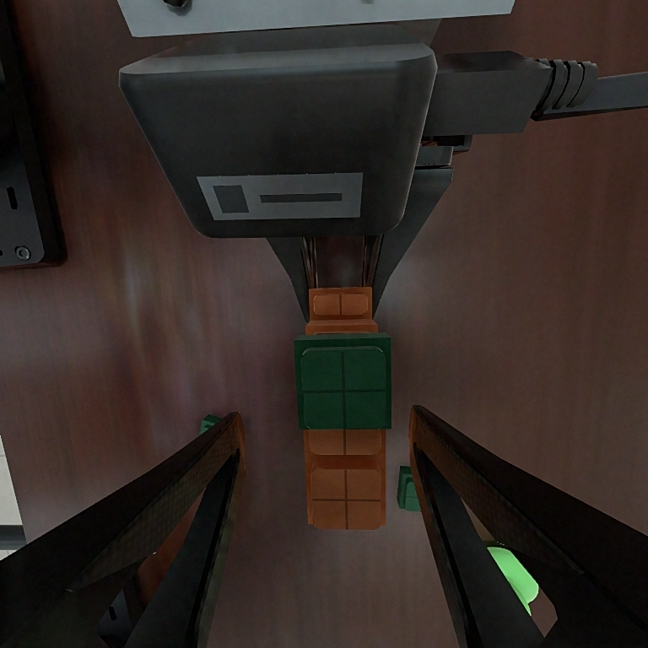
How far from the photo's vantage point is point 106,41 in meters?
0.177

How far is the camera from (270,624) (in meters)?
0.245

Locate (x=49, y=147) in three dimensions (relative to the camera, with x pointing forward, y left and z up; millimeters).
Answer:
(190, 201, 130)

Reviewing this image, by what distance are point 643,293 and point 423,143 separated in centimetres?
19.4

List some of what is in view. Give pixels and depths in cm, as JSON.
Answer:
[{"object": "green toy block", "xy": [326, 367], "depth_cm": 8.0}, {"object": "orange brick", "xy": [345, 478], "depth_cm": 9.6}]

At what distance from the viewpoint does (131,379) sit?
0.214 metres

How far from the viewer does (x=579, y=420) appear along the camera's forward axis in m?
0.200

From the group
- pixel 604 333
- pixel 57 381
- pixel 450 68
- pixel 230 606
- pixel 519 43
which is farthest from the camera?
pixel 230 606

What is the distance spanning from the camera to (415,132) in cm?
3.6

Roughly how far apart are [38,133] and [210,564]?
0.295m

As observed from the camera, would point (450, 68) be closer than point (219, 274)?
Yes

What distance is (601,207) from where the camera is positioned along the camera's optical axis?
0.580ft

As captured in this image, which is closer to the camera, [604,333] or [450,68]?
[450,68]

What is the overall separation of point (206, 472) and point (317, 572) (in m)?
0.252

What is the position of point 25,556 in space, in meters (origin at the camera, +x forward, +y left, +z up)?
(0.038, 0.044, -0.034)

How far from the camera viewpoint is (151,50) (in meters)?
0.177

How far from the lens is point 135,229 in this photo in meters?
0.195

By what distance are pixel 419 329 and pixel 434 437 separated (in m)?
0.134
